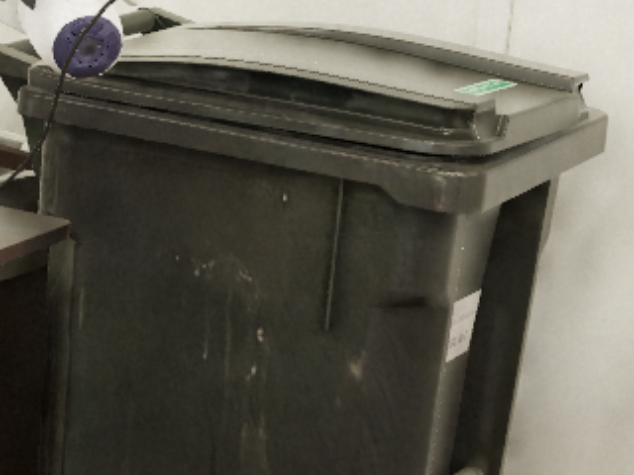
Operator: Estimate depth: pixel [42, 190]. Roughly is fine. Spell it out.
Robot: Three hundred thirty-two centimetres.
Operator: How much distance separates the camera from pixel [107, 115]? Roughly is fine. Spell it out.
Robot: Three hundred twenty-three centimetres.
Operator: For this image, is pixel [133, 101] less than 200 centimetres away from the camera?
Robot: No.
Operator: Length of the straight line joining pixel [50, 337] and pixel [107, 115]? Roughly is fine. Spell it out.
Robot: Thirty centimetres.
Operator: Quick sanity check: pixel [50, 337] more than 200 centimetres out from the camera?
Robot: Yes.
